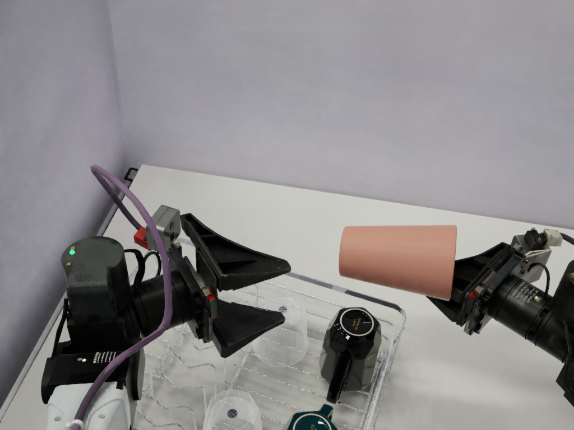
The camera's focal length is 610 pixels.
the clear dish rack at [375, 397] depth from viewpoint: 81.5 cm.
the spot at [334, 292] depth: 104.5 cm.
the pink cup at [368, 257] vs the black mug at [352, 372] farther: The black mug.
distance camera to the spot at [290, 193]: 122.5 cm.
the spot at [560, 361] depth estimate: 96.2 cm.
